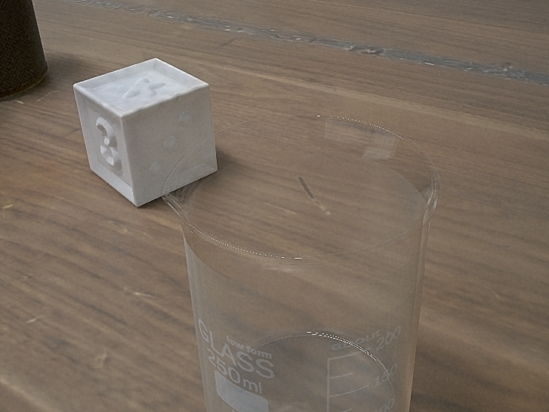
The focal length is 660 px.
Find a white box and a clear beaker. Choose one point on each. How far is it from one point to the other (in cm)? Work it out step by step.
White box: at (146, 114), depth ≈ 32.2 cm
Clear beaker: at (297, 335), depth ≈ 16.6 cm
Offset across the image ≈ 9.6 cm
Depth offset = 32.2 - 16.6 = 15.6 cm
Straight-line distance = sqrt(offset across the image^2 + depth offset^2) = sqrt(9.6^2 + 15.6^2) = 18.3 cm
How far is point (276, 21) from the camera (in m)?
0.579
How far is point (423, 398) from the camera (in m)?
0.232
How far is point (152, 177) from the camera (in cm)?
34.1
